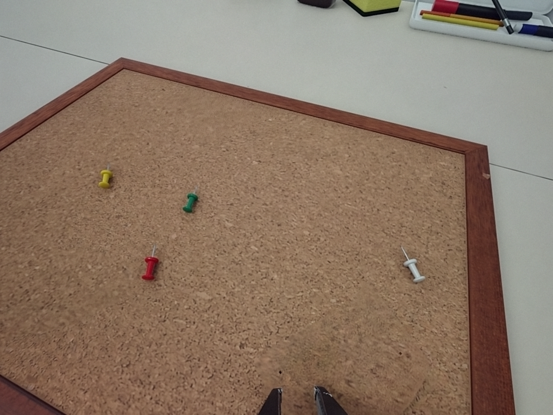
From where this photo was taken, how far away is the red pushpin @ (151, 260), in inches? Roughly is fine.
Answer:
Around 6 in.
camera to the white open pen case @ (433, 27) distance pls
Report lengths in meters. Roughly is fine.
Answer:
Around 0.41 m.
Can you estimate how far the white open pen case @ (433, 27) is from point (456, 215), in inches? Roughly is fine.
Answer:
Around 14 in.
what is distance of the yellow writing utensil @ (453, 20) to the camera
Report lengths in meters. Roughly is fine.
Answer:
Around 0.41 m.
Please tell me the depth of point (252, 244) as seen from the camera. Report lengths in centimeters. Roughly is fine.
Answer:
Around 18 cm.
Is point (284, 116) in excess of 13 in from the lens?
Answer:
No.
